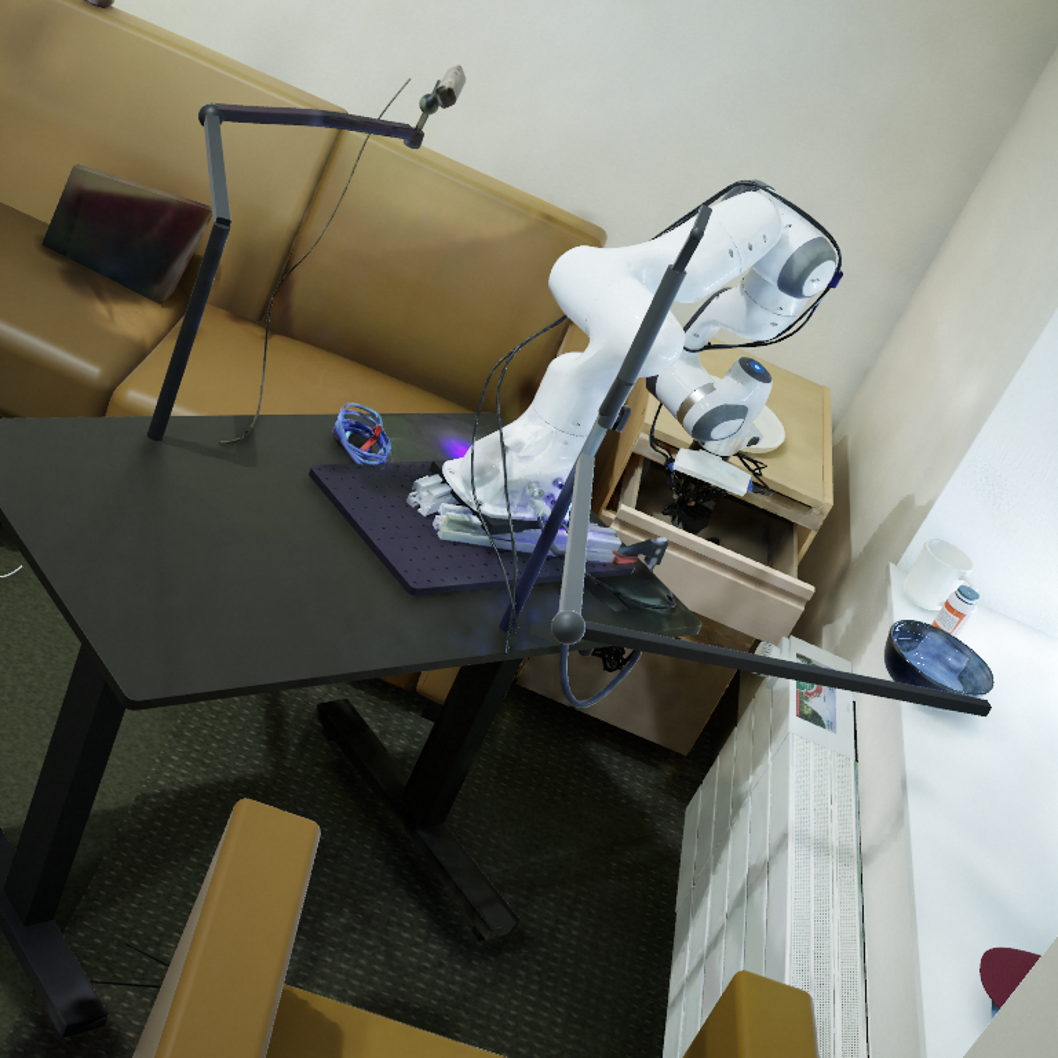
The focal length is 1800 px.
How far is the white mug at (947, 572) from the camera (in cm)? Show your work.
Physical size ~ 12.3 cm
Endpoints: (928, 609), (960, 549)
Size in pixels = sqrt((960 - 928)**2 + (609 - 549)**2) = 68 px
Distance from the camera = focal length * physical size / size in pixels = 1800 * 12.3 / 68 = 325.6 cm
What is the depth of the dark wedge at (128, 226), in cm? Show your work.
Physical size ~ 28.2 cm
Endpoints: (62, 193), (191, 258)
Size in pixels = sqrt((191 - 62)**2 + (258 - 193)**2) = 144 px
Distance from the camera = focal length * physical size / size in pixels = 1800 * 28.2 / 144 = 352.5 cm
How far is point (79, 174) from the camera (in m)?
3.545
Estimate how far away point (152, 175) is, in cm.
367.4
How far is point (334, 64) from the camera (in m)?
3.873
